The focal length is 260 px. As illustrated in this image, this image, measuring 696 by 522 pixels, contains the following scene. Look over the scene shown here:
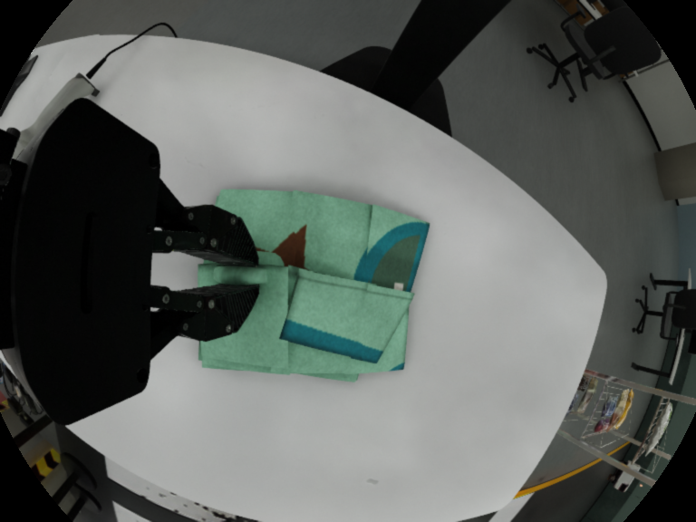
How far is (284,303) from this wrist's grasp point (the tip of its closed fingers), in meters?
0.039

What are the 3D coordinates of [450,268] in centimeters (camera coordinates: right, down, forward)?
(11.7, 0.9, 28.2)

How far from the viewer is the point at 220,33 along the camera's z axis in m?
0.888

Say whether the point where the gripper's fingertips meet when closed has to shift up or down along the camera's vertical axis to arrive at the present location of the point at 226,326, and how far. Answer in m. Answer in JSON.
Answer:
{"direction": "down", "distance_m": 0.028}

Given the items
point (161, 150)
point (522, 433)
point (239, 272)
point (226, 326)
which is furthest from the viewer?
point (522, 433)

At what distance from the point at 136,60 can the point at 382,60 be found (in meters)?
0.852

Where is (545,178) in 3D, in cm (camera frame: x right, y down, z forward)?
(126.2, -52.5, 128.4)

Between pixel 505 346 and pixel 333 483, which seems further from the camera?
pixel 505 346

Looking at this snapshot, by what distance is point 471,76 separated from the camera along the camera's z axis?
117.9 cm

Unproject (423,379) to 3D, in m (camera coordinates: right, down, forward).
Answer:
(0.089, 0.139, 0.277)

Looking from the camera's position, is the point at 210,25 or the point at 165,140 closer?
the point at 165,140

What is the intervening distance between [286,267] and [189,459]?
28.7cm

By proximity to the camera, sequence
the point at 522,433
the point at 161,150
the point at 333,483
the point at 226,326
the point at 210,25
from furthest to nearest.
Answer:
the point at 210,25
the point at 522,433
the point at 333,483
the point at 161,150
the point at 226,326

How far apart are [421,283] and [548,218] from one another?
0.258 meters

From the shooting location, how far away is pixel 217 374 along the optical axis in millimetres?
230

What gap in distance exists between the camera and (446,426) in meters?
0.286

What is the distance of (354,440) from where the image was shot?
0.260 meters

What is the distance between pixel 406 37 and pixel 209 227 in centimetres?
67.2

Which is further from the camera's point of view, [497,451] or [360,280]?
[497,451]

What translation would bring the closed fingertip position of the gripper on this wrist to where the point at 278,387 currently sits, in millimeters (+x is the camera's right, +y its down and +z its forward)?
(9, 120, 53)

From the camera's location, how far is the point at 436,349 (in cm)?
28.0

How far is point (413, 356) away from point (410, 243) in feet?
0.416

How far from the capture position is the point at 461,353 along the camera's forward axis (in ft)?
0.943

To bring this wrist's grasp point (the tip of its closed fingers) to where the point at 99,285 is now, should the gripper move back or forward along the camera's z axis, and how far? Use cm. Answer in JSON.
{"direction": "back", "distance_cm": 14.3}

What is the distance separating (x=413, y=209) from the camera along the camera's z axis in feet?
0.894

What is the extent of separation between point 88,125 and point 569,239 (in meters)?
0.542

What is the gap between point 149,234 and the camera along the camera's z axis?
0.218 ft
